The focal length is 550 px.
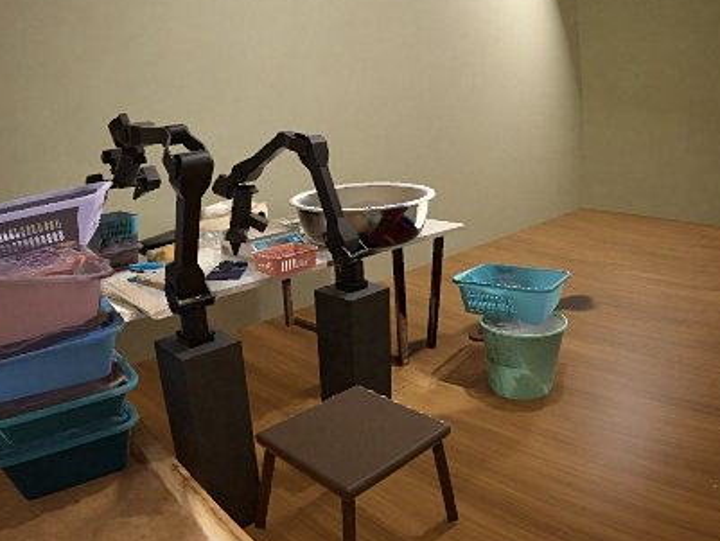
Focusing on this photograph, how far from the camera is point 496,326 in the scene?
5.886ft

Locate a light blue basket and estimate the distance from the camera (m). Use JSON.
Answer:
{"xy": [518, 301], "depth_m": 1.746}

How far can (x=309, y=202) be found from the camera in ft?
6.718

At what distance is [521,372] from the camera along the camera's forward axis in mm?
1723

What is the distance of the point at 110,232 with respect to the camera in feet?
4.995

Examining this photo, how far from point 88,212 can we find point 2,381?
0.335 m

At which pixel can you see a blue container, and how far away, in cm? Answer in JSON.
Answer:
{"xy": [87, 342], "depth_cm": 84.3}

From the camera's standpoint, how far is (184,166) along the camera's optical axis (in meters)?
0.935

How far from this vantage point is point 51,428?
0.852 m

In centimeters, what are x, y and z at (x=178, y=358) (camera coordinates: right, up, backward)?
(-35.8, -17.6, -104.0)

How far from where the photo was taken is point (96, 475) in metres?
0.937

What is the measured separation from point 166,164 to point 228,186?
1.950 ft

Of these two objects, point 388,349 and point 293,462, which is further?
point 388,349

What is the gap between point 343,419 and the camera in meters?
1.194

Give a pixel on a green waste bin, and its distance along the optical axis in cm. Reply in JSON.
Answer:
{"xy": [526, 367], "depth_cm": 171.0}

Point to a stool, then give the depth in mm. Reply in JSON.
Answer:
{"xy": [365, 434], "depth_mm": 1134}

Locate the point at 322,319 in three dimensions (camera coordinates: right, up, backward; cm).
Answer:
(-9.8, -12.7, -143.5)

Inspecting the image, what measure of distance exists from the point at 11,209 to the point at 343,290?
2.756 feet

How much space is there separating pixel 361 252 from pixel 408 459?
55.1 centimetres

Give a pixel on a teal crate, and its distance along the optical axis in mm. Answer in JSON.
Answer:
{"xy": [88, 405], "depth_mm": 881}

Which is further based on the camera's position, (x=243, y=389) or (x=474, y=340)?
(x=474, y=340)

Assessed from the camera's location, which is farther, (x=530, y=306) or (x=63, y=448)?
(x=530, y=306)
